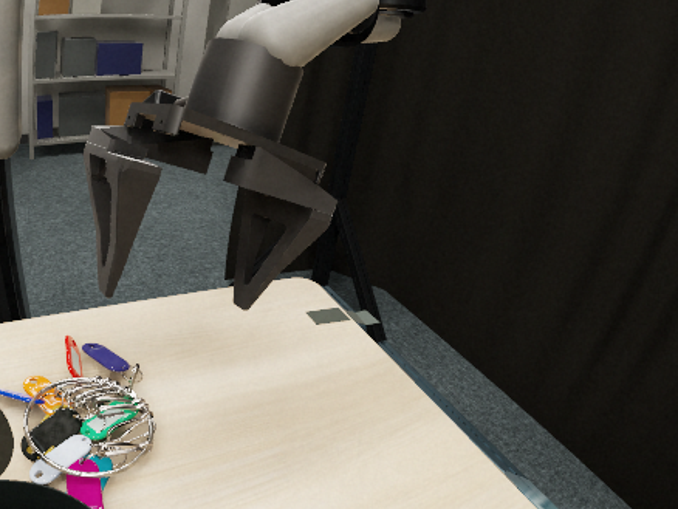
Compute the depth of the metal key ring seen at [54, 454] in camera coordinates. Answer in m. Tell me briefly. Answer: Roughly 0.241 m from the viewpoint.
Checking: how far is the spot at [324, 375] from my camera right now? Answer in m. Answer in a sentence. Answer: The depth is 0.373 m.
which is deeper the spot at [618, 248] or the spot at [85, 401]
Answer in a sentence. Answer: The spot at [618, 248] lies farther out.
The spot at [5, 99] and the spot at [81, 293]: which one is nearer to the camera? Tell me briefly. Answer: Should be the spot at [5, 99].
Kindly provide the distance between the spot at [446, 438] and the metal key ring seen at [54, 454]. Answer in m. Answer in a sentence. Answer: They're about 0.275 m apart.
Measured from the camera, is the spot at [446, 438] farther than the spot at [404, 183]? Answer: No
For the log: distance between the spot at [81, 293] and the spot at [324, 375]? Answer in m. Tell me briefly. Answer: Close to 1.468 m.
